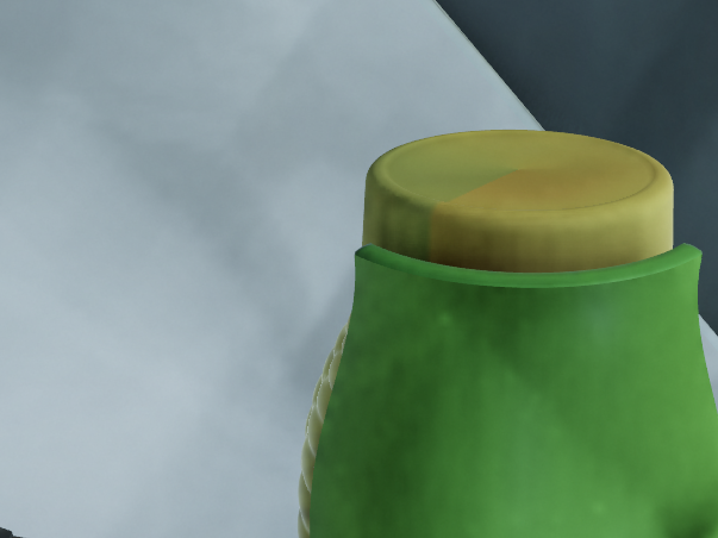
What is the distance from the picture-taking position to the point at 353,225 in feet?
0.724

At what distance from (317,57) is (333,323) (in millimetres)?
52

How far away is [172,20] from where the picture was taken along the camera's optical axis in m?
0.190

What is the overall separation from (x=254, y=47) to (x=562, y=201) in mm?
121

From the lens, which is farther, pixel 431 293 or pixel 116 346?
pixel 116 346

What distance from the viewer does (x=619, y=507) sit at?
8.3cm

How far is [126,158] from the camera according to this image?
0.193 metres

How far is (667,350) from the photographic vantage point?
3.30 inches

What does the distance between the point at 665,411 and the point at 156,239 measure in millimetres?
130

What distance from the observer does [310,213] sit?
0.705ft

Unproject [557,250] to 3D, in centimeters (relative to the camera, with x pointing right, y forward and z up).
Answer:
(1.5, 8.4, 0.1)

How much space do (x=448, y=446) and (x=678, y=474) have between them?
0.018 m

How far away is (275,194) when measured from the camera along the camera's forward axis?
0.210 m

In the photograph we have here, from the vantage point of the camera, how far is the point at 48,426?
0.200 metres

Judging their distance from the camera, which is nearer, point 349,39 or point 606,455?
point 606,455

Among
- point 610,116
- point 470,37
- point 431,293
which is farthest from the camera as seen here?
point 610,116

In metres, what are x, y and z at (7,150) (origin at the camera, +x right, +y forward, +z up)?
(-0.055, 0.182, 0.019)
